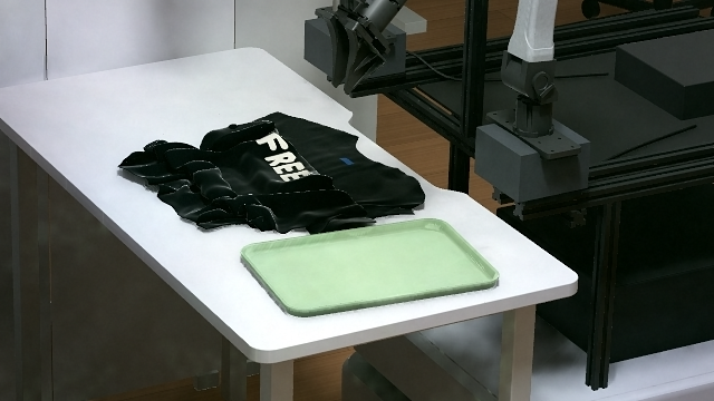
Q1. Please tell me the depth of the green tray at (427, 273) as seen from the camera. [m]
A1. 4.40 m

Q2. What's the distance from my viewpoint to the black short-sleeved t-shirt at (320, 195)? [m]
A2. 4.60 m

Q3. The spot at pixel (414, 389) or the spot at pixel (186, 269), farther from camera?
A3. the spot at pixel (414, 389)

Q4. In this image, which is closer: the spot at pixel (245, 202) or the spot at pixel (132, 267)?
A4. the spot at pixel (245, 202)

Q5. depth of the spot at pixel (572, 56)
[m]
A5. 5.26 m

